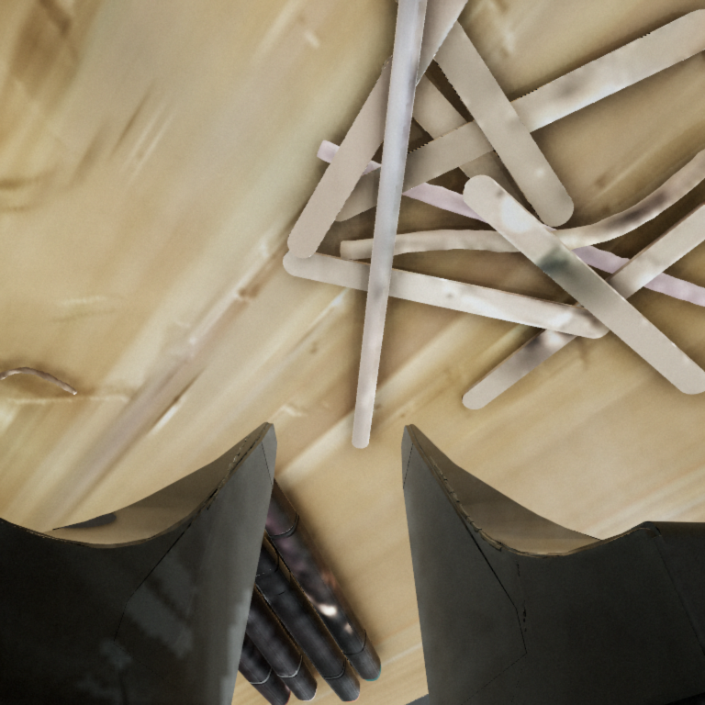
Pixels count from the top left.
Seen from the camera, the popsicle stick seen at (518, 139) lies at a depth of 14.0 centimetres.
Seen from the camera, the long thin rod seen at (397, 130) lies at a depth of 13.6 centimetres.
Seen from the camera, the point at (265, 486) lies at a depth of 13.3 centimetres.
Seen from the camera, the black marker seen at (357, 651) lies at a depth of 26.0 centimetres.
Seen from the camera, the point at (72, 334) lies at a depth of 20.0 centimetres.
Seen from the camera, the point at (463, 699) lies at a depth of 8.0 centimetres.
